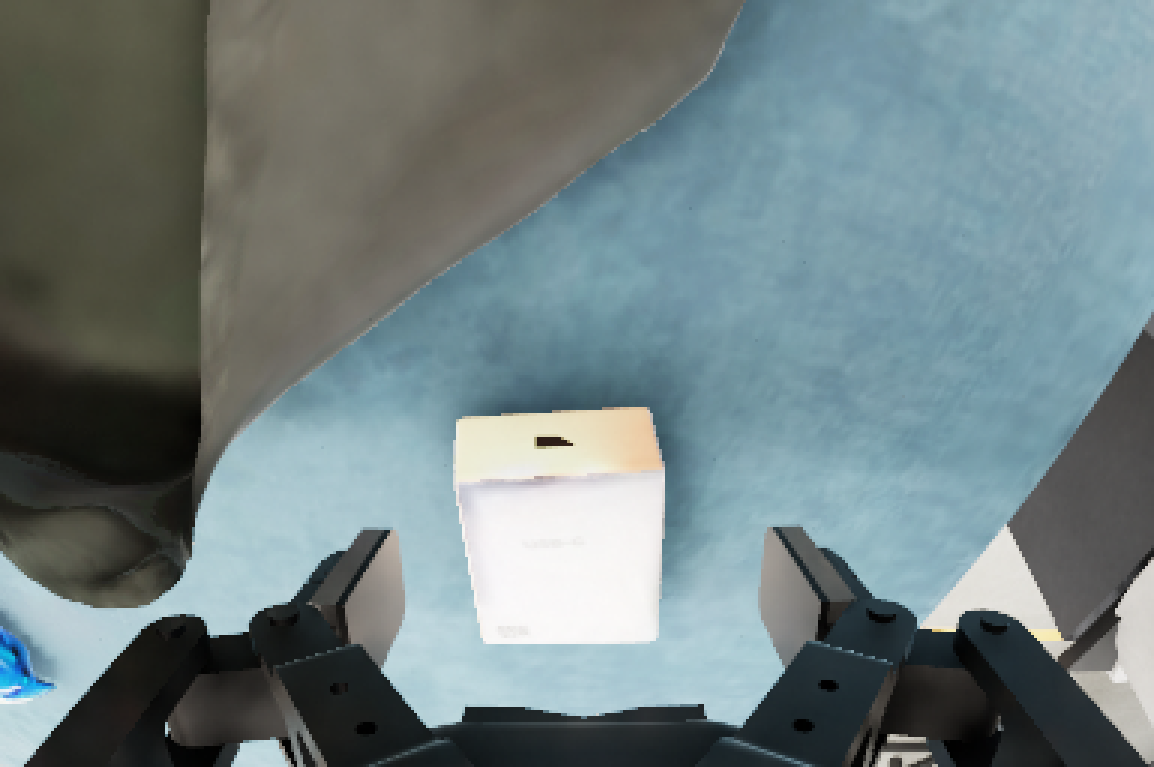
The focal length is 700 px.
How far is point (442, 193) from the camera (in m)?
0.124
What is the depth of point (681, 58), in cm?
10.2
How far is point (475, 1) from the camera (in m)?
0.108
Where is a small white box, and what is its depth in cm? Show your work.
Pixel: (523, 519)
Edges: (462, 525), (661, 525)
Apparent span = 661 - 462 = 199 px
Physical span ~ 5.2 cm
Distance from the camera = focal length * physical span / apparent span = 700 * 5.2 / 199 = 18.3 cm
